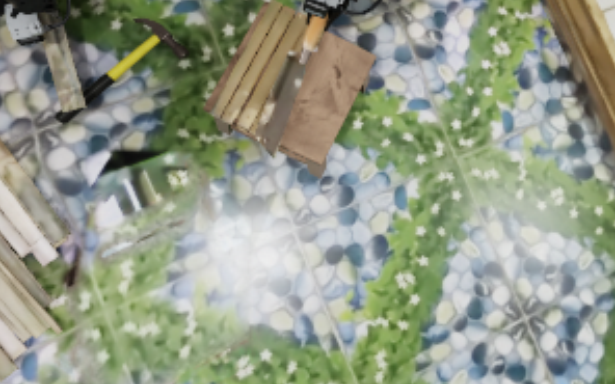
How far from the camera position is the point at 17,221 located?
120.5cm

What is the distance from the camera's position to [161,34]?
120.9 cm

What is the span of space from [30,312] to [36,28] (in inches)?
22.97

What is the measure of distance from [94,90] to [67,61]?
0.08 m

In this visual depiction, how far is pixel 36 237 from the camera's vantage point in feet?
3.95

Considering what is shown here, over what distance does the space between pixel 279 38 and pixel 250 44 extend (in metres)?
0.06

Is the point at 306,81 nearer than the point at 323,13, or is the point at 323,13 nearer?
the point at 323,13

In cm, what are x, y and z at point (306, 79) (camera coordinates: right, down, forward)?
(0.0, -21.9, 96.8)

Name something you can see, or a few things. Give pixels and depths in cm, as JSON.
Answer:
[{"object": "orange handled cleaver", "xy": [277, 125], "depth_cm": 94.8}, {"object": "wooden slat panel", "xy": [291, 34], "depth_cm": 95.7}]

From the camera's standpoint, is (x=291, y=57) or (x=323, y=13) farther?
(x=291, y=57)

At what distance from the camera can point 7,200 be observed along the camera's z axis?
120.6 centimetres

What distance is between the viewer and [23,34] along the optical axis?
3.421 feet

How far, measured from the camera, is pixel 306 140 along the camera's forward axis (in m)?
0.97

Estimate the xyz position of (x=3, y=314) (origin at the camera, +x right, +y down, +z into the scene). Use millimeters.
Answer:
(-605, 236, 1206)

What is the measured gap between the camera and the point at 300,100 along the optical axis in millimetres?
968

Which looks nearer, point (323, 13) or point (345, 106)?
point (323, 13)

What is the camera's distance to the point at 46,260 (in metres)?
1.21

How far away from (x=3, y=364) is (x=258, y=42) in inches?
32.74
